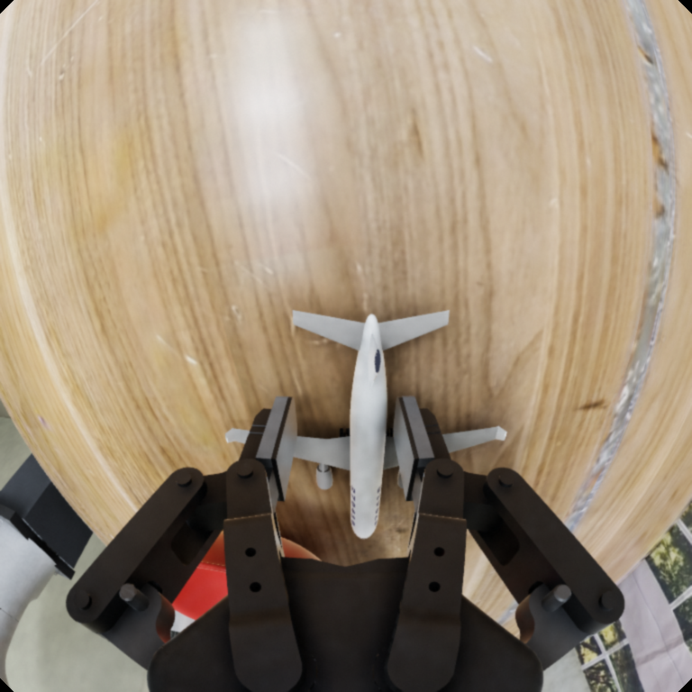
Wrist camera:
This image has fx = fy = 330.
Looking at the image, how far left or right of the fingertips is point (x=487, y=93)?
To line the gripper up with point (x=487, y=93), it needs to move 53 mm right.
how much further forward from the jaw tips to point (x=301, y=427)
Moving straight along its axis, the tool tip reaches the level of point (x=301, y=427) after 22 mm.
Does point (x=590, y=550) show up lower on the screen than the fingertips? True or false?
True.
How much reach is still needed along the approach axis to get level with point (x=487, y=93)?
The approach-axis offset between the TCP and point (x=487, y=93) is 21 mm.
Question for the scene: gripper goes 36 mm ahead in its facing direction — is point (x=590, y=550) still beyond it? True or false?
False.
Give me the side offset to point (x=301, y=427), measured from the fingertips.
Seen from the wrist camera, point (x=301, y=427) is offset from the fingertips by 22 mm left.
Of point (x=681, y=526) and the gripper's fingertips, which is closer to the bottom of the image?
Point (x=681, y=526) is closer to the bottom edge than the gripper's fingertips.
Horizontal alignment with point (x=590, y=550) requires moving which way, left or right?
In the photo, point (x=590, y=550) is found to the right of the gripper.
